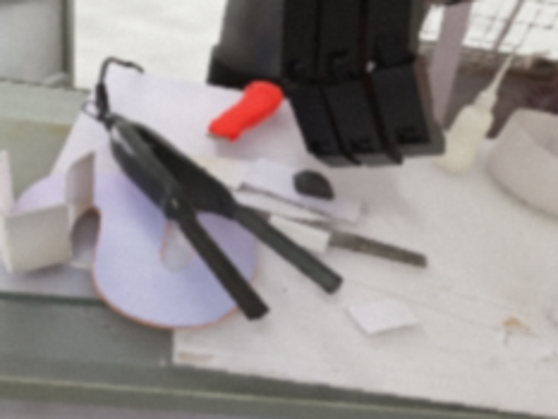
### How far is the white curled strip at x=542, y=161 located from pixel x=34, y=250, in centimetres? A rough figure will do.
Approximately 50 centimetres.

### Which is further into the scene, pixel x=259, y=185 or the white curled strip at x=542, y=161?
That would be the white curled strip at x=542, y=161.

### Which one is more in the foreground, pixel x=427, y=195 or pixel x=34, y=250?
Pixel x=34, y=250, it seems.

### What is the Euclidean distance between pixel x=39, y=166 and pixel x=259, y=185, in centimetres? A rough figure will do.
I'd say 20 centimetres.

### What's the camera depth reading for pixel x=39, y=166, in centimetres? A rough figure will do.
It's 46 centimetres away.

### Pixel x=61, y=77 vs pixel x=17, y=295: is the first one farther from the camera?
yes

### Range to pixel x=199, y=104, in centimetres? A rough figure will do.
Estimated at 61 centimetres.

